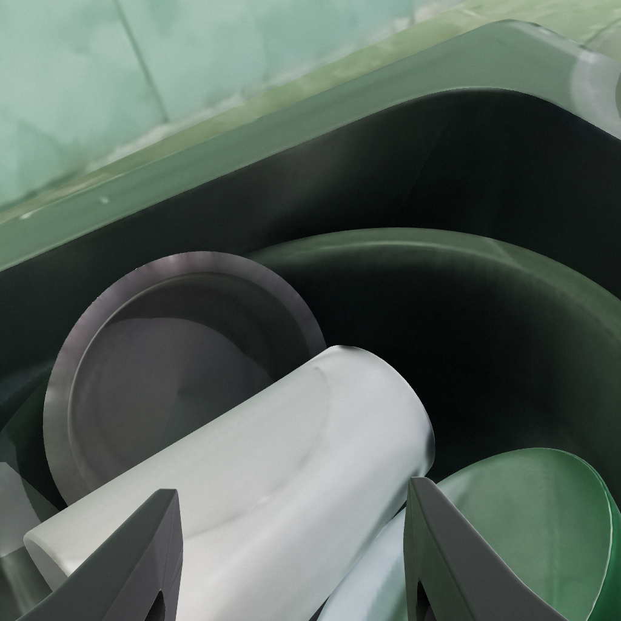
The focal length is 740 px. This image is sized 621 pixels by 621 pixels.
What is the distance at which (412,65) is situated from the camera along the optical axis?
450 millimetres

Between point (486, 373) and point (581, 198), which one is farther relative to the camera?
point (486, 373)

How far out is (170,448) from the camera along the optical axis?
0.338 m

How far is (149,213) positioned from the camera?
407 millimetres

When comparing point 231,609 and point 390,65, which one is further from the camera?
point 390,65

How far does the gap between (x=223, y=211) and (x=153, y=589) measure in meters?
0.338

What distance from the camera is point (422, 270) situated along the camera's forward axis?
1.342 feet

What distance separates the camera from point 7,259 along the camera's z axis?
40.6 cm

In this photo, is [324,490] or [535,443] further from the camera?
[535,443]

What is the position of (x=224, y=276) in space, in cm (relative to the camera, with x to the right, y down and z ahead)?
(-4.6, -1.8, 39.4)

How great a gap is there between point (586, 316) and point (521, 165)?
4.61 inches

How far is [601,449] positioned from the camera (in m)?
0.354

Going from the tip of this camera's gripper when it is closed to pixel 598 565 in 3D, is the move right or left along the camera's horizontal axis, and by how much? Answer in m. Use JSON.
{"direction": "right", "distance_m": 0.118}

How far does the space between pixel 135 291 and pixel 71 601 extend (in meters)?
0.294

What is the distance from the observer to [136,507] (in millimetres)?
301

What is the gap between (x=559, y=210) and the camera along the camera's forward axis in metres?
0.407

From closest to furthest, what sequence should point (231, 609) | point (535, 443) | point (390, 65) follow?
1. point (231, 609)
2. point (535, 443)
3. point (390, 65)

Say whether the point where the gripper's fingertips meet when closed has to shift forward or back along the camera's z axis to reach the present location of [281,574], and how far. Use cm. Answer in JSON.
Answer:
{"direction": "forward", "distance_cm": 18.9}

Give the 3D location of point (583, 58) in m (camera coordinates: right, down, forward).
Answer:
(0.147, -0.136, 0.402)

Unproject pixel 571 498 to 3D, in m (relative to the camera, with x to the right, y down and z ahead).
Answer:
(0.108, 0.078, 0.308)

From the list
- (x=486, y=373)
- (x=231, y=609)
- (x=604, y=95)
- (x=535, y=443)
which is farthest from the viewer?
(x=486, y=373)

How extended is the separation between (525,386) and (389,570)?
0.407 ft

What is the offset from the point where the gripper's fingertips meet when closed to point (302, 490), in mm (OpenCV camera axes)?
(0, 45, 202)

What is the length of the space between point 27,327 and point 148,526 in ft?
1.144

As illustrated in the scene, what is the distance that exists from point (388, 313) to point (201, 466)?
0.536ft

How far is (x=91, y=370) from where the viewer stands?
1.287 ft

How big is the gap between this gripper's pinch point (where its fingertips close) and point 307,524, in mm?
207
